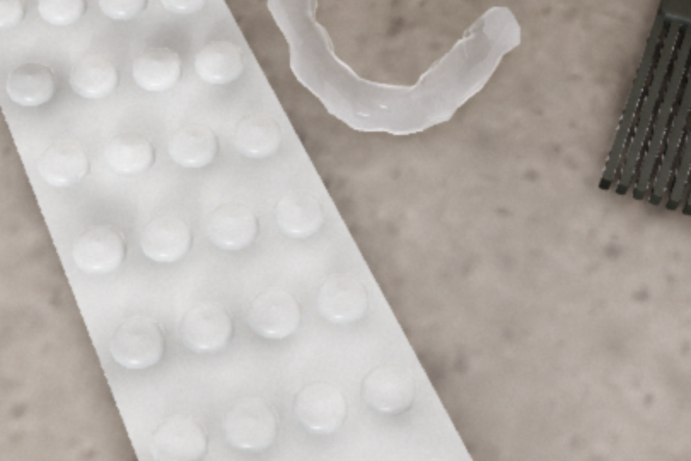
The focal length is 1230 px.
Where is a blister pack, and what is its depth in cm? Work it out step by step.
Location: (203, 366)
Edge pixels: (83, 317), (341, 217)
Size in pixels = √((341 − 83)² + (317 − 217)²) = 277 px
Real size ≈ 5.0 cm
Distance from the camera = focal length × real size / size in pixels = 1230 × 5.0 / 277 = 22.2 cm
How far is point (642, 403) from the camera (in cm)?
21.1
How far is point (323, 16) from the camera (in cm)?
25.1
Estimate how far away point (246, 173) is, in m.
0.230
